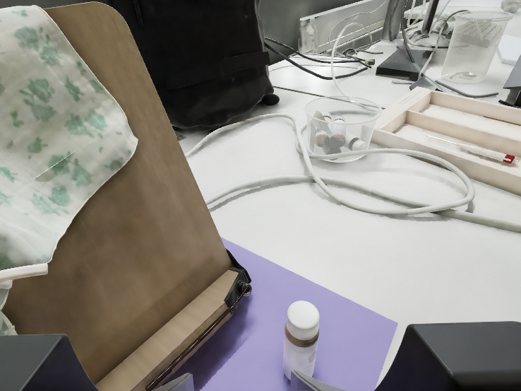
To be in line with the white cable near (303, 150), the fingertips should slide 10.3 centimeters to the right.
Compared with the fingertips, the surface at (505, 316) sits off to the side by 23.7 centimeters to the right.
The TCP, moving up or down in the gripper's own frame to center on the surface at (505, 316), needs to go 6.7 centimeters down.
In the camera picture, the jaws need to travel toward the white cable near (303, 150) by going up.
